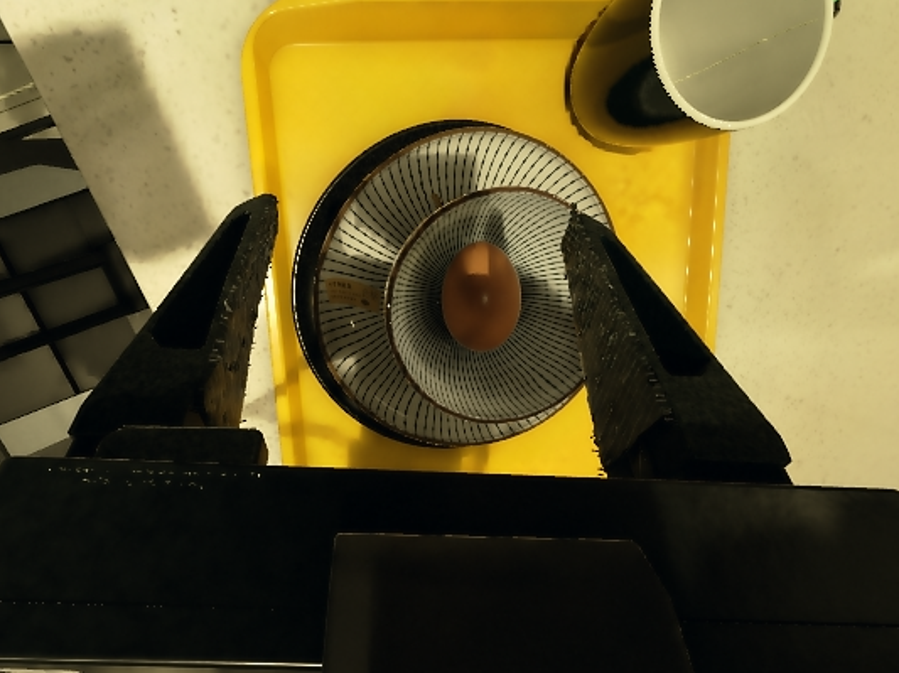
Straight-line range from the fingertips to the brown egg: 128 millimeters.
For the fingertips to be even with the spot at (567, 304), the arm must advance 85 millimeters.
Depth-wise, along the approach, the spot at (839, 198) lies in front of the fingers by 200 millimeters.
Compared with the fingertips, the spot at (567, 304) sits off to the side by 90 millimeters right.
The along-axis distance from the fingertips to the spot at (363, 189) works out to 121 millimeters.
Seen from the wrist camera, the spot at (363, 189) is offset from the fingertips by 23 millimeters left.
